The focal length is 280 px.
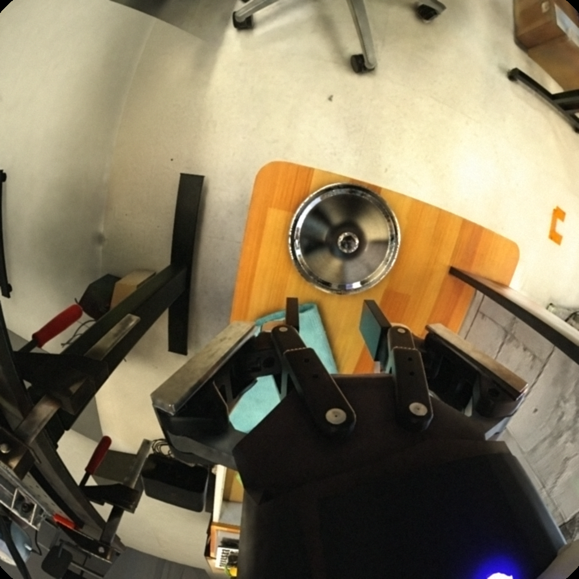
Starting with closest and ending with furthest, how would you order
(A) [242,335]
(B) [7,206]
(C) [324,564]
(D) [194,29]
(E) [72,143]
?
(C) [324,564] < (A) [242,335] < (D) [194,29] < (E) [72,143] < (B) [7,206]

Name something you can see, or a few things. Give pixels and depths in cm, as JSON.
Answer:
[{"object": "office chair", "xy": [364, 60], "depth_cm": 56.1}, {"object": "silver pot lid", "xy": [335, 243], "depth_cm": 23.0}]

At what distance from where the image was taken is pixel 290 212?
0.225 meters

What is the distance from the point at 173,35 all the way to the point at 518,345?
1095mm

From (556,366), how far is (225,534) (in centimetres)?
71.5

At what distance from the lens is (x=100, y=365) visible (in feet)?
0.672

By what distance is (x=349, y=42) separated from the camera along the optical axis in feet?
1.912

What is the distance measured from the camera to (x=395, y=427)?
2.86 inches

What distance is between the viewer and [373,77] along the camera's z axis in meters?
0.626

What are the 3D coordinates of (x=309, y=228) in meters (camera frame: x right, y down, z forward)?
(0.016, -0.052, 0.228)

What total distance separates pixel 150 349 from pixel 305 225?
3.104 ft

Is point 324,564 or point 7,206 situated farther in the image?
point 7,206

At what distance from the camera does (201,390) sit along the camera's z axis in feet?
0.273

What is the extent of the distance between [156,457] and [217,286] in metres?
1.062

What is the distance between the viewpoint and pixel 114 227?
2.563 feet

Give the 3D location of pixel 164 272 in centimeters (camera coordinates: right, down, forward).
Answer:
(-33.6, -4.5, 68.9)

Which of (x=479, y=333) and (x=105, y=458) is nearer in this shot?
(x=479, y=333)

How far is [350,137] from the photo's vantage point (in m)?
0.698
